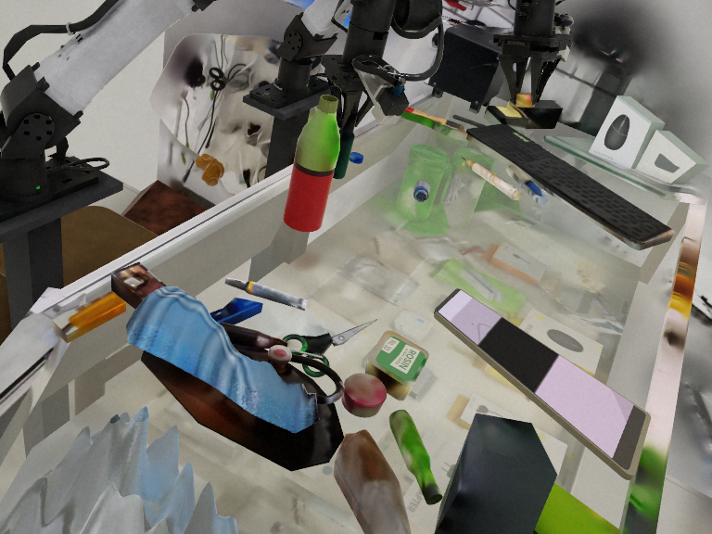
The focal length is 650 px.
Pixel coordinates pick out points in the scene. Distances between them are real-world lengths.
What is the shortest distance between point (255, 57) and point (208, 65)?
0.588 feet

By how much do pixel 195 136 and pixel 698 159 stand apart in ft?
4.654

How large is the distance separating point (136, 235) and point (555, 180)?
0.857 metres

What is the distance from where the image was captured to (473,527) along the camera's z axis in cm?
55.4

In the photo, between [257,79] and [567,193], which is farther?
[257,79]

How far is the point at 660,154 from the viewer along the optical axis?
132.8 centimetres

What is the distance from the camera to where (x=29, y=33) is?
29.13 inches

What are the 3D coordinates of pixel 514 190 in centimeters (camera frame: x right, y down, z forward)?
(27.6, -13.4, 112.8)

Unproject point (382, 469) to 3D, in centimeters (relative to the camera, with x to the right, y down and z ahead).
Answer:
(2.4, 18.5, 59.0)

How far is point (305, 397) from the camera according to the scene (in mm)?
600

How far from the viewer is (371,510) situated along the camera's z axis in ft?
1.817

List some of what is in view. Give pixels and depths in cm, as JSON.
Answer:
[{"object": "tall dark box", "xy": [484, 474], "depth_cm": 53.2}, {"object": "round tub", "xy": [362, 387], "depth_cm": 66.1}, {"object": "long flat slab", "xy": [615, 415], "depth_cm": 72.8}, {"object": "rosin solder paste tin", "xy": [393, 358], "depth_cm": 69.7}, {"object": "blue striped pouch", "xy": [239, 400], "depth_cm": 59.5}]

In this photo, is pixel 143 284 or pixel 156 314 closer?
pixel 156 314

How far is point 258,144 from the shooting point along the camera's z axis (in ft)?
6.272

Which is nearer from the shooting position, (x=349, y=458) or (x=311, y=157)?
(x=349, y=458)

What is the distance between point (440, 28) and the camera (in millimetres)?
936

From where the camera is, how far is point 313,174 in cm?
85.4

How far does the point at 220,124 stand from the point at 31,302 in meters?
1.179
